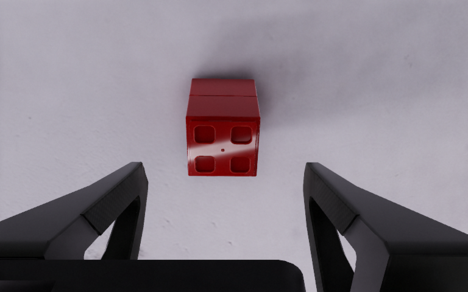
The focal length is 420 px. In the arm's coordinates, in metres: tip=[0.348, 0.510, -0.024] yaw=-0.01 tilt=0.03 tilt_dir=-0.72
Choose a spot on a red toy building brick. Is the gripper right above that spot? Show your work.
Red toy building brick: pixel (223, 135)
Going straight down, the gripper lands at: (225, 148)
Error right in the image ≈ -0.001 m
Error up in the image ≈ 0.007 m
Image right, in the arm's axes = (cos(yaw), sin(yaw)) = (cos(-0.01), sin(-0.01)) = (1.000, -0.010)
Image up, in the arm's axes = (-sin(yaw), cos(yaw)) = (0.010, 1.000)
Move = error right × image right + error up × image up = -0.001 × (1.000, -0.010) + 0.007 × (0.010, 1.000) = (-0.001, 0.007) m
Goal = tip + move = (0.348, 0.510) + (-0.001, 0.007) = (0.347, 0.517) m
Distance to move = √((-0.001)² + 0.007²) = 0.007 m
Lined up (within 0.02 m)? 0.007 < 0.02, so yes
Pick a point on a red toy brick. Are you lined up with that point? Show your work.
Red toy brick: pixel (209, 89)
Going straight down, the gripper lands at: (225, 148)
Error right in the image ≈ -0.007 m
Error up in the image ≈ 0.015 m
Image right, in the arm's axes = (cos(yaw), sin(yaw)) = (cos(-0.01), sin(-0.01)) = (1.000, -0.010)
Image up, in the arm's axes = (-sin(yaw), cos(yaw)) = (0.010, 1.000)
Move = error right × image right + error up × image up = -0.007 × (1.000, -0.010) + 0.015 × (0.010, 1.000) = (-0.007, 0.015) m
Goal = tip + move = (0.348, 0.510) + (-0.007, 0.015) = (0.341, 0.525) m
Distance to move = √((-0.007)² + 0.015²) = 0.017 m
Lined up (within 0.02 m)? 0.017 < 0.02, so yes
